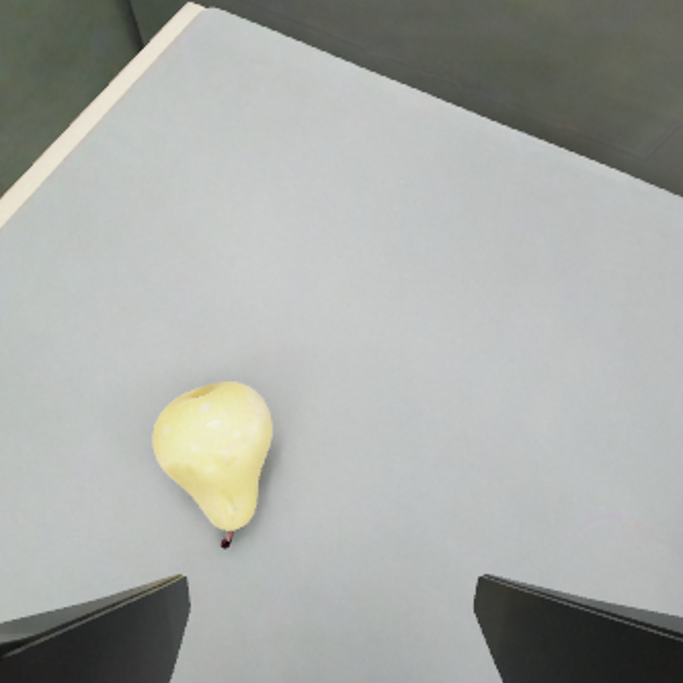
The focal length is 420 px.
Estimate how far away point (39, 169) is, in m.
0.383
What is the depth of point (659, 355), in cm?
31.9
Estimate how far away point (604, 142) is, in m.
0.530
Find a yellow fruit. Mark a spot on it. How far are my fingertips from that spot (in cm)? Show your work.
Where the fingertips would meet: at (332, 590), depth: about 10.9 cm
Yellow fruit: at (236, 423), depth: about 23.8 cm
Forward = object depth - fingertip depth = 23.8 - 10.9 = 12.9 cm
Right of the fingertips: about -4.5 cm
Down from the fingertips: about -1.5 cm
Total distance = sqrt(forward^2 + right^2 + down^2) = sqrt(12.9^2 + (-4.5)^2 + (-1.5)^2) = 13.7 cm
